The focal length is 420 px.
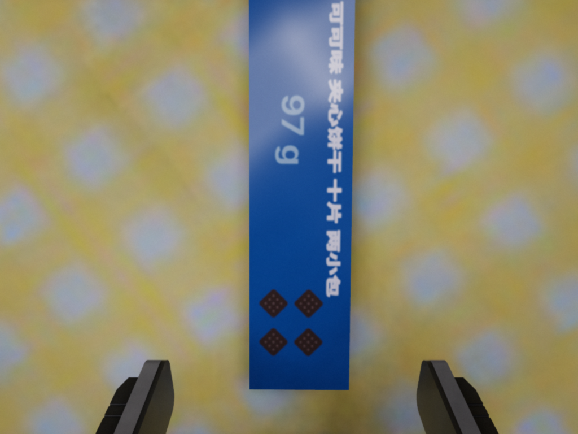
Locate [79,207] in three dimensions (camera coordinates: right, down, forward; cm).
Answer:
(-11.8, -0.5, 23.3)

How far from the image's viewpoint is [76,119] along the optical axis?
23.0 centimetres

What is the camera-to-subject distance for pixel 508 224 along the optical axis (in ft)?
0.76

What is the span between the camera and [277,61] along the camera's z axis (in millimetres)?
181

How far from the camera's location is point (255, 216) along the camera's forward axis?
0.19 metres

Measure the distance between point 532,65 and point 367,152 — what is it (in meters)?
0.10

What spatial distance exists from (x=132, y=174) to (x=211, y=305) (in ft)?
0.28

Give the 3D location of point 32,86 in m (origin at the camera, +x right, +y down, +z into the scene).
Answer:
(-0.141, -0.072, 0.229)

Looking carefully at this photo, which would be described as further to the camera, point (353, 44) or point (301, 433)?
point (301, 433)

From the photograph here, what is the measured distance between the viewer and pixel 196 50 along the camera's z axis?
0.23m

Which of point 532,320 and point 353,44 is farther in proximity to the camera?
point 532,320

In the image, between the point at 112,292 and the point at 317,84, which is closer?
the point at 317,84

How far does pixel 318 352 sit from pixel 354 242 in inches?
2.70

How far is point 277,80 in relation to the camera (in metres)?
0.18

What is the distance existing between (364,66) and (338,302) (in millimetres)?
128

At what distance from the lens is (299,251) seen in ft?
0.61

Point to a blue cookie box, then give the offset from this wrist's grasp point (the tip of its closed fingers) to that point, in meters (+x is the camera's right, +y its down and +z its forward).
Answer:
(320, 188), offset (0.012, -0.066, 0.037)

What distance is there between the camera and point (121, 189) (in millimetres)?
232
